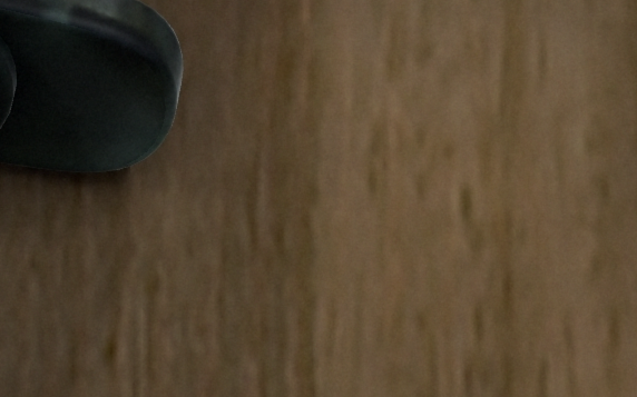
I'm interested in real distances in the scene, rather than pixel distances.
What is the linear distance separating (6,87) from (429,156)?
0.194 ft

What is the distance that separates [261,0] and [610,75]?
4.6 centimetres

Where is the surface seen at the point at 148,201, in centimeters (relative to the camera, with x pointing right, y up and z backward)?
(-2.1, 0.0, -53.7)

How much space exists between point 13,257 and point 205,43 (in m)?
0.04

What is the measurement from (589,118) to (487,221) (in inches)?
0.94

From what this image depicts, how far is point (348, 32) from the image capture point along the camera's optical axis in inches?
22.09

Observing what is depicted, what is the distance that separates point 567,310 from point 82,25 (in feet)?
0.23

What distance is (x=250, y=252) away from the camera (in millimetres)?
533

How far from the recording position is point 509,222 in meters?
0.54

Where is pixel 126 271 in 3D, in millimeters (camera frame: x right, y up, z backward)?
(-23, -9, -528)

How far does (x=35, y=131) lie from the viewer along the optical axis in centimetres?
52.9

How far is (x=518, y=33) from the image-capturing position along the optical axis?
565 millimetres

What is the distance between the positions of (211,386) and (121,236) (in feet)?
0.08

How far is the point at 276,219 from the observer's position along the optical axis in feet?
1.76

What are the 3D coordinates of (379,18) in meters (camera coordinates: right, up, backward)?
(0.008, 0.023, -0.564)

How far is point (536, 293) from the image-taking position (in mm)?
534

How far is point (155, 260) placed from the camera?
0.53 m

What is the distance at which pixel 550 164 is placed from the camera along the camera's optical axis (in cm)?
55.0
